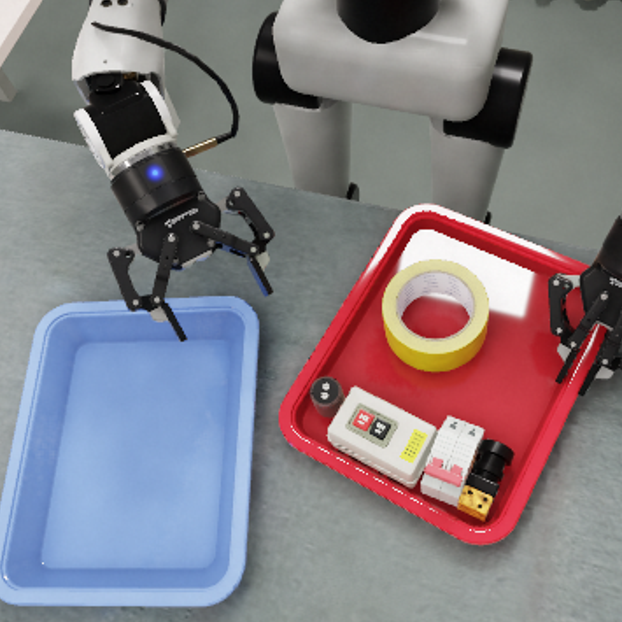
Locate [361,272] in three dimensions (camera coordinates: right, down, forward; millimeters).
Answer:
(59, -45, 894)

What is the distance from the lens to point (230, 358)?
0.87 meters

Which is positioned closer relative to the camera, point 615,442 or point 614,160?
point 615,442

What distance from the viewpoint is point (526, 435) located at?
2.567 feet

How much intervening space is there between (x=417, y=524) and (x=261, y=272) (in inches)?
11.41

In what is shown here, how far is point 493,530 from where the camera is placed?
0.73 meters

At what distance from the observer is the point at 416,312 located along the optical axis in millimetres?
859

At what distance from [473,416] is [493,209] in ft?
3.48

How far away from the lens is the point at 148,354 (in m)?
0.88

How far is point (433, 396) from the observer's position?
32.05 inches

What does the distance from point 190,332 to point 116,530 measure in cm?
22.3

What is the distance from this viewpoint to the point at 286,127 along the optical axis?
1106 millimetres

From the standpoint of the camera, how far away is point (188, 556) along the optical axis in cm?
77.9

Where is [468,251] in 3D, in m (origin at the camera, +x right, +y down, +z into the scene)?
(0.180, -0.068, 0.883)

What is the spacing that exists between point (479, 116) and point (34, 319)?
0.60 metres

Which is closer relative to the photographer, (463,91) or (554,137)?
(463,91)

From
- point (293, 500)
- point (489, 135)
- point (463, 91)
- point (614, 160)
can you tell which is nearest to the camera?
point (293, 500)

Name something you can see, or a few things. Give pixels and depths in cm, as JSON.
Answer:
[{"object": "blue tray", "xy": [144, 521], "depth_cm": 80.0}, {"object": "off-white switch box", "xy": [382, 447], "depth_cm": 74.6}, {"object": "white circuit breaker", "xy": [440, 468], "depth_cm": 71.5}, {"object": "yellow tape", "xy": [396, 296], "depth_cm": 81.4}]
